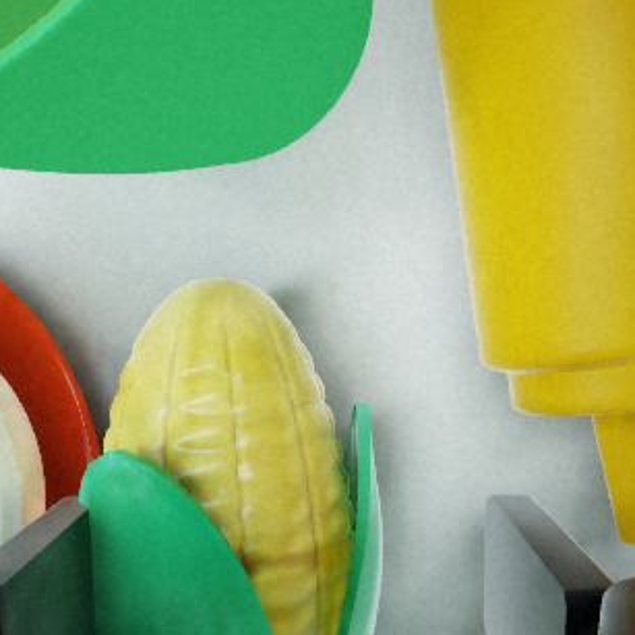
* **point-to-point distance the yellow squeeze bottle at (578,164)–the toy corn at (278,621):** 6.8 centimetres
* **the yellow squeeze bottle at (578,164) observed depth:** 8.7 centimetres
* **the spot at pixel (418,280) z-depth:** 12.8 centimetres
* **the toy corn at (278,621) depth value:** 9.9 centimetres
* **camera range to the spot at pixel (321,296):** 13.3 centimetres
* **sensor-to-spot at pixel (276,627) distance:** 9.9 centimetres
